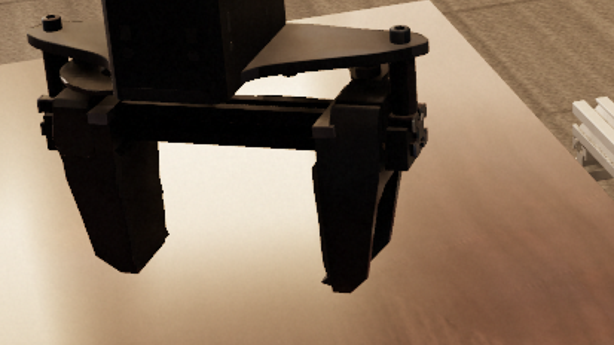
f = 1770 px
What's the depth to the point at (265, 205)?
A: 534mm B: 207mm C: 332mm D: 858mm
D: 858mm
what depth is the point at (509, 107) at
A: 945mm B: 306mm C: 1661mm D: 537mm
A: 945mm
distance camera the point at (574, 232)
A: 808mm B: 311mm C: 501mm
A: 808mm
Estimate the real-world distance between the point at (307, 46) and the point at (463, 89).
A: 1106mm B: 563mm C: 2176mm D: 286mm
B: 563mm
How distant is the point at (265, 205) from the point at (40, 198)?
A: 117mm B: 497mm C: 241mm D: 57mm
A: 117mm
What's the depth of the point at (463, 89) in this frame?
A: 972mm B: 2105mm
A: 972mm
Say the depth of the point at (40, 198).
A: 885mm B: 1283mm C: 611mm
A: 885mm
